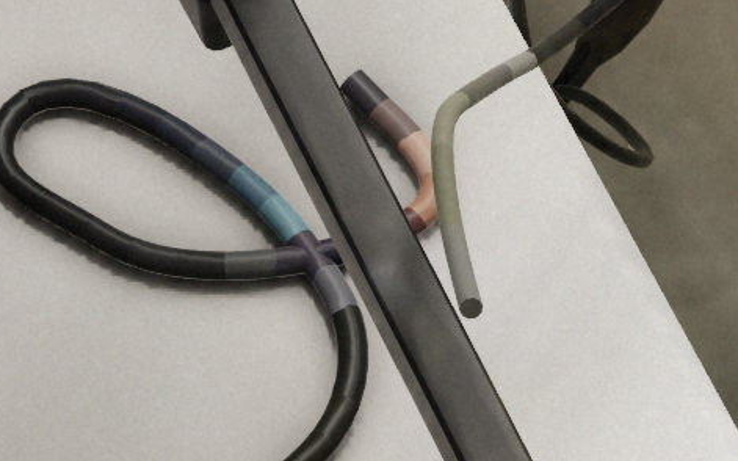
the surface at x=716, y=373 camera range: 2.58 m.
the surface at x=57, y=235 distance from viewpoint: 1.59 m.
camera-to-surface at x=550, y=435 distance: 1.55 m.
sensor-to-surface at x=436, y=123 distance: 1.21 m.
